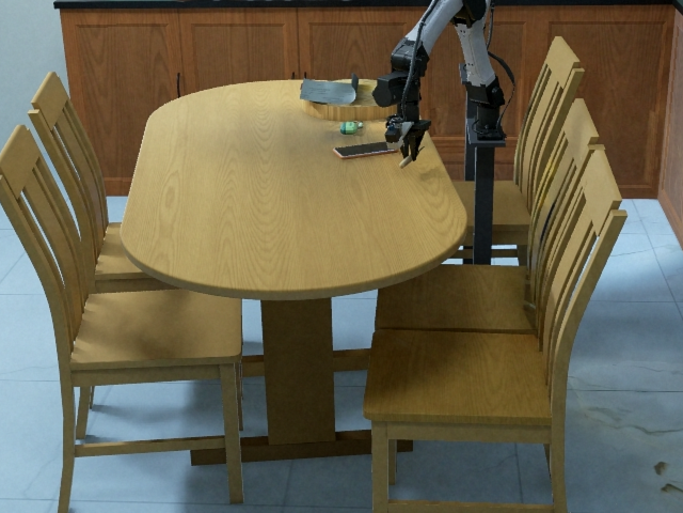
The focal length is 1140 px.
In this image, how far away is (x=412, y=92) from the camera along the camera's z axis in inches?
111.10

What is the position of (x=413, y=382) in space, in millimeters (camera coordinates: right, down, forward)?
(164, 285, 2601)

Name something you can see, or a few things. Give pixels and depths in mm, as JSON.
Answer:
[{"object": "phone", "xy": [384, 150], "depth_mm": 3042}, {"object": "grey sandpaper sheet", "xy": [318, 90], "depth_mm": 3436}, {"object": "chair", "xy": [404, 369], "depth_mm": 2655}]

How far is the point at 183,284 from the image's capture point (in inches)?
92.81

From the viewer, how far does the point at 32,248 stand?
2.596m

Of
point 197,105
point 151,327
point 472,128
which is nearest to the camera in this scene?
point 151,327

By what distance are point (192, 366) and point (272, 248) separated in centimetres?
44.2

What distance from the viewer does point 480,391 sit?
2.555 m

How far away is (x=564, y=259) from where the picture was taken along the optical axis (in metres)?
2.535

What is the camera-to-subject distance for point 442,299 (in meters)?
2.984

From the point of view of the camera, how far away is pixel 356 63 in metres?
4.653

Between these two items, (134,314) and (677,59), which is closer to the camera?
(134,314)

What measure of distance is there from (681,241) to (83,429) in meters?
2.361

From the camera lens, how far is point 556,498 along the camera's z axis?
99.70 inches

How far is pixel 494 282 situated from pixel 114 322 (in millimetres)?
1005

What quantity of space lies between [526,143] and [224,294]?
1565 mm

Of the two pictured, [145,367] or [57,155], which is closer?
[145,367]

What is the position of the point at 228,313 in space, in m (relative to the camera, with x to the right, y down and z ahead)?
(-0.289, 0.146, 2.939)
